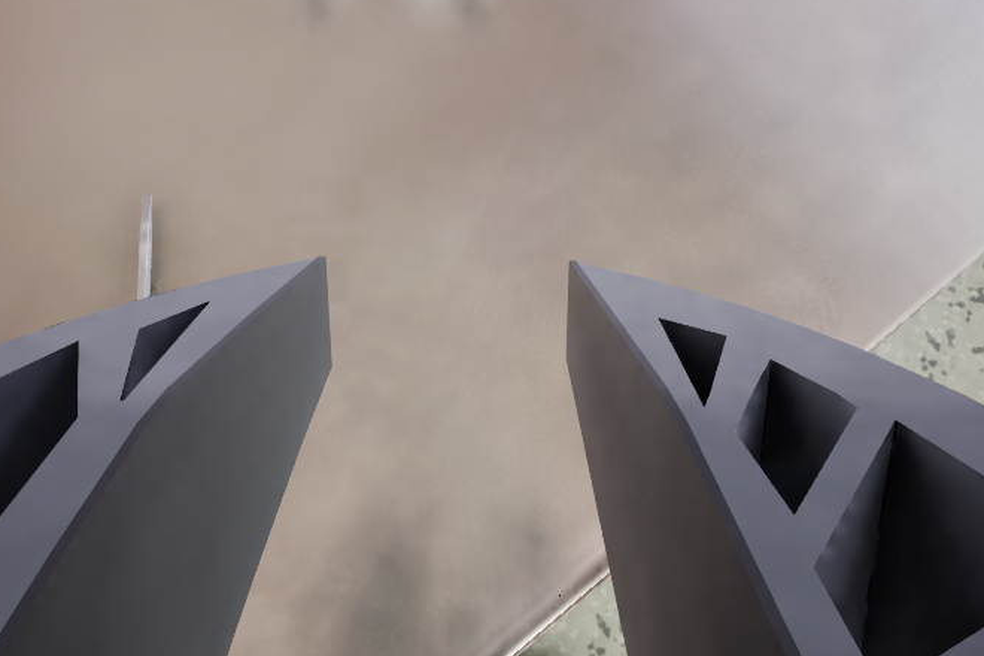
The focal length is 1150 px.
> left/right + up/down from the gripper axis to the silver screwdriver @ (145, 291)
It's 5.9 cm to the left and 3.7 cm down in the gripper's frame.
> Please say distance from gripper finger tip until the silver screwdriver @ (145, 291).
Estimated at 11.8 cm.
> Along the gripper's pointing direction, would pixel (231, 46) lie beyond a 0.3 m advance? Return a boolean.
False
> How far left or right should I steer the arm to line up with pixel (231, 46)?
Probably 4.7 cm to the left.
